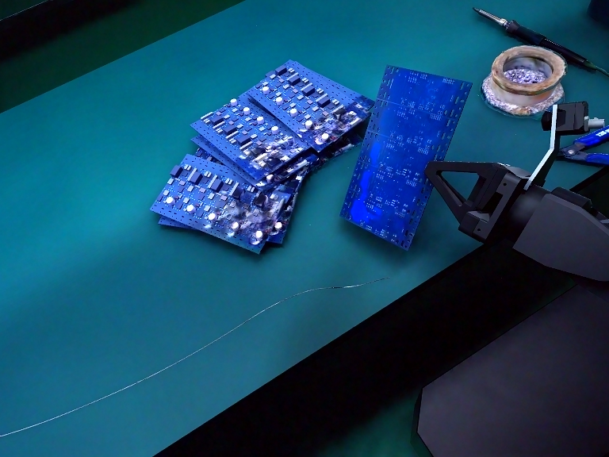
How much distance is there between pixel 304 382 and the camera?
1148mm

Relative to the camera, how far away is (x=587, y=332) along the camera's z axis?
0.872 metres

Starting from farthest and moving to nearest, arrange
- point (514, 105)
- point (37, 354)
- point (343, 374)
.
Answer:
point (343, 374) > point (514, 105) > point (37, 354)

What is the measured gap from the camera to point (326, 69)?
0.733 meters

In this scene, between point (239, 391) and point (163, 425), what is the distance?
0.290ft

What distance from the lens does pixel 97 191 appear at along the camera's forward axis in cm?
65.7

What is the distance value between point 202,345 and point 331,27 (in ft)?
2.091

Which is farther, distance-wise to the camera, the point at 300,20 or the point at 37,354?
the point at 300,20

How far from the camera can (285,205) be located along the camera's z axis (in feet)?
1.818

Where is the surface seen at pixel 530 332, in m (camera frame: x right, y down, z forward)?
(0.489, 0.225, 0.889)

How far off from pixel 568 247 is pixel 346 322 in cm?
23.9

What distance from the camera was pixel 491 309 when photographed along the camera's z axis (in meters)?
1.179

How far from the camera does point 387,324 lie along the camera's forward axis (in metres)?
1.201

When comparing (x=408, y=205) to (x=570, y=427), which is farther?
(x=570, y=427)

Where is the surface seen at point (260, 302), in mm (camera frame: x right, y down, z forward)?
(-55, 92, 510)

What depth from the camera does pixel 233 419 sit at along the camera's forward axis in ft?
3.691

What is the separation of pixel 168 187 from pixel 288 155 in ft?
0.601
